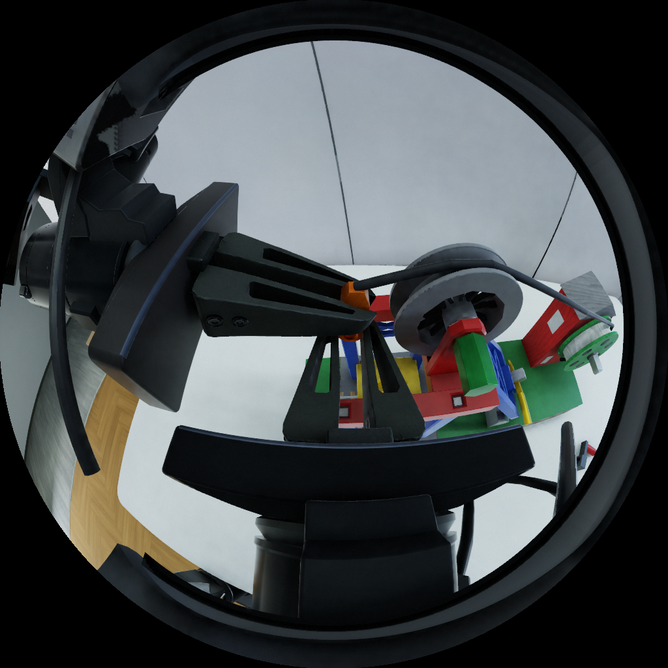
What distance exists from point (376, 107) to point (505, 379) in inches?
14.43

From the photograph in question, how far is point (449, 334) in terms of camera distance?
3.68 inches

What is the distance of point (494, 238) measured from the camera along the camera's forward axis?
322 mm

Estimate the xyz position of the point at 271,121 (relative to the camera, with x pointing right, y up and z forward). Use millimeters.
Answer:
(-89, 305, 222)

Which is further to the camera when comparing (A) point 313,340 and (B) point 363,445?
(A) point 313,340

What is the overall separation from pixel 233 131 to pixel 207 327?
1.168 feet

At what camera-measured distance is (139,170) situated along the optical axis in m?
0.081

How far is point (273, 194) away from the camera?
0.334 metres

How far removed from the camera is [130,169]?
0.072 m

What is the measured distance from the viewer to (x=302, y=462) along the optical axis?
0.047 metres

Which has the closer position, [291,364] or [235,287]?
[235,287]

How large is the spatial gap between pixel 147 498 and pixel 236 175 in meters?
0.595

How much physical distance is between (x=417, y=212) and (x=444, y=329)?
0.954ft

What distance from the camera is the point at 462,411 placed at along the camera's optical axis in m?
0.109

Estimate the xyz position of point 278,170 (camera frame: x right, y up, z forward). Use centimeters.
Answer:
(-8.7, 25.9, 29.5)

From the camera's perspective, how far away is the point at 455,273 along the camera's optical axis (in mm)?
75

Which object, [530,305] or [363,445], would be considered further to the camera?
[530,305]
